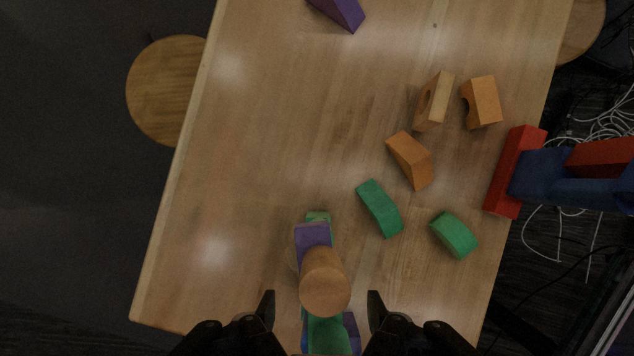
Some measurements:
Sanity check: how long is the green triangle block @ <374, 195> really, in cm?
Around 10.3 cm.
The orange triangle block @ <398, 143> and the wooden cylinder block @ <335, 293>: which of them is farther from the lens?
The orange triangle block.
Which one is more distant from the lens: the blue block @ <586, 193> or the green triangle block @ <374, 195>?
The green triangle block.
Sanity check: how long is the orange triangle block @ <398, 143> really, in cm?
Around 10.3 cm.
Along the viewing direction, how far away is the orange block @ <436, 109>, in cm?
Around 38.6 cm.
Could you estimate how far the long red block @ <501, 180> is from the camera, in cm?
Around 43.4 cm.
Does the wooden cylinder block @ <335, 293> fit in 1.5 cm of space side to side?
No.
